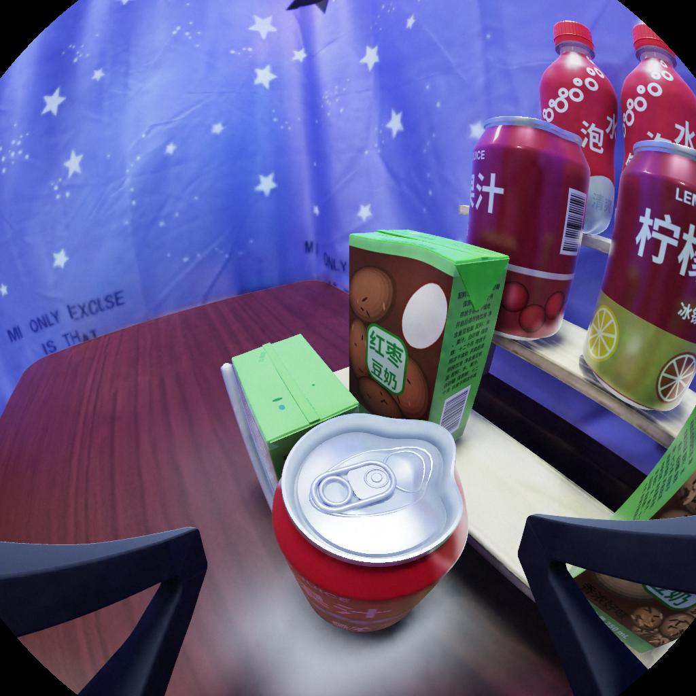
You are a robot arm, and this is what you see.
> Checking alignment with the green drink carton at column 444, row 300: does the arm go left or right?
right
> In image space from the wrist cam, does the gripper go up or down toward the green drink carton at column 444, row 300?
up
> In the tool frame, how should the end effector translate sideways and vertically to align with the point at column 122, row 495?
left 0.180m, down 0.064m
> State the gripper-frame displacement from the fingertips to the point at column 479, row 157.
right 0.060m, up 0.145m, forward 0.059m
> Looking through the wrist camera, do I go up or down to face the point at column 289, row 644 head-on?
down
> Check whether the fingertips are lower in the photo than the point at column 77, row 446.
yes
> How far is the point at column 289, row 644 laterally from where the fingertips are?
left 0.035m
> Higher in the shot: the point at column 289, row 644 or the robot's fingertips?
the robot's fingertips
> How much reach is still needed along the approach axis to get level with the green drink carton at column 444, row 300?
0.042m
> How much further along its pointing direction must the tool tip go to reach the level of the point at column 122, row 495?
0.109m
